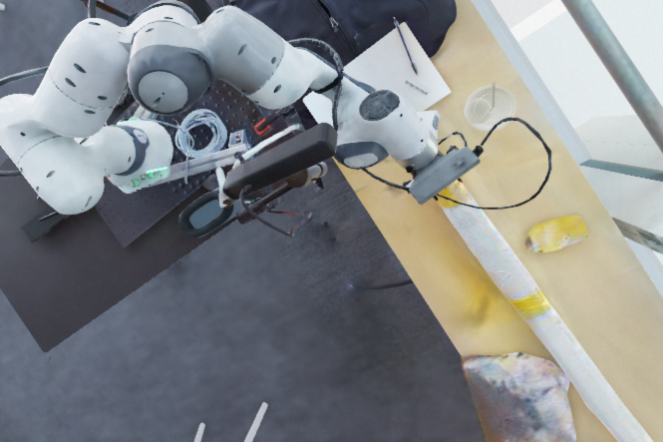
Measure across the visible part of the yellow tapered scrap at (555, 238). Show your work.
True span ≈ 7.0 cm
Endpoints: (550, 220), (559, 249)
Apparent span = sqrt((559 - 550)^2 + (249 - 220)^2) = 30 px
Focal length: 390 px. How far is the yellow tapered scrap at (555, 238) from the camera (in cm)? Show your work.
Depth = focal length * true span / apparent span = 390 * 7.0 / 30 = 91.0 cm
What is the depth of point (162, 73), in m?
0.528
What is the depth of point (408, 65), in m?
0.924
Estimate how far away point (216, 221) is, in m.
0.999
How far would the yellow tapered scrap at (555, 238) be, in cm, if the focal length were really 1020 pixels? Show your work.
Depth = focal length * true span / apparent span = 1020 * 7.0 / 30 = 238.0 cm
